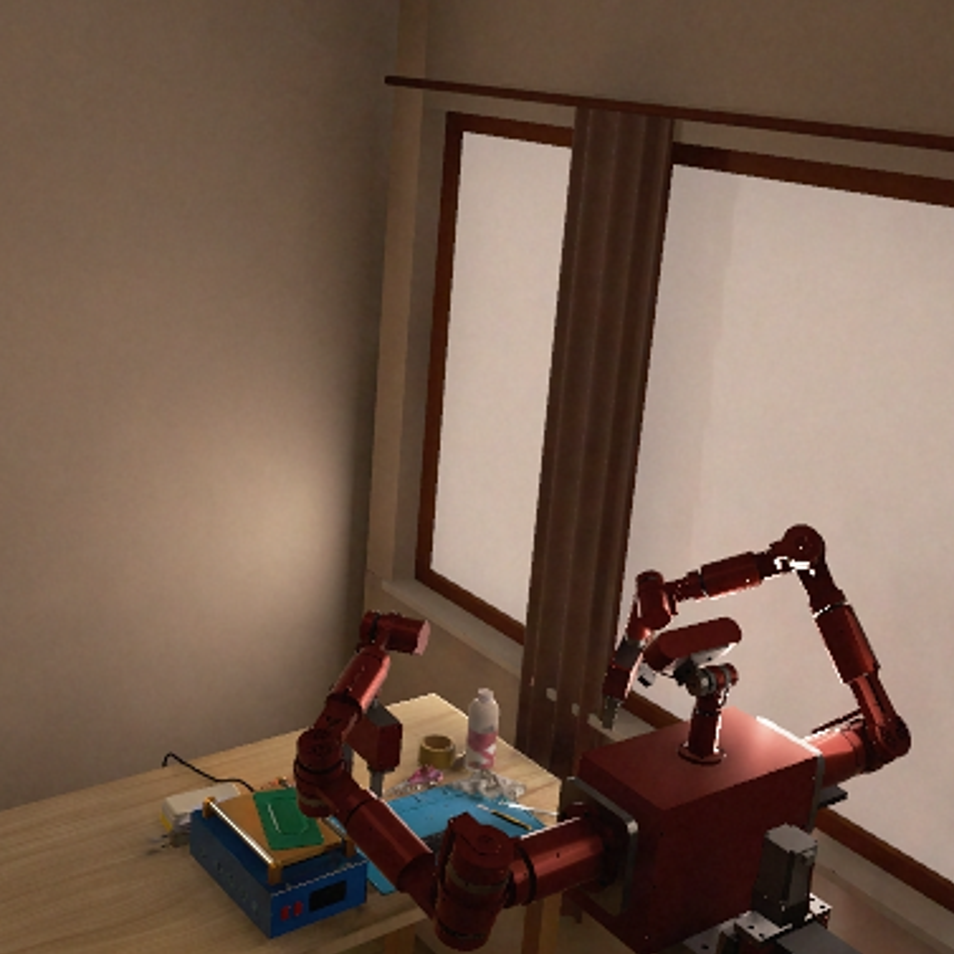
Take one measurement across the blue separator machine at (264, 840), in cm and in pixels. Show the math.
Actual span ≈ 26.2 cm
Endpoints: (227, 799), (333, 915)
Span in pixels = √((333 − 227)² + (915 − 799)²) = 157 px
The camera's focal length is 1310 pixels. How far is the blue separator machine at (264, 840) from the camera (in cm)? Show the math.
Depth = focal length × actual span / span in pixels = 1310 × 26.2 / 157 = 218.6 cm
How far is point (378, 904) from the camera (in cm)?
209.6
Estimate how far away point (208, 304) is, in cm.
287.6
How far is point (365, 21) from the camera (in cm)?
291.7
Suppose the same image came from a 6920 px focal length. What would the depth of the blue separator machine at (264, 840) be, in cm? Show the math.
Depth = focal length × actual span / span in pixels = 6920 × 26.2 / 157 = 1154.8 cm
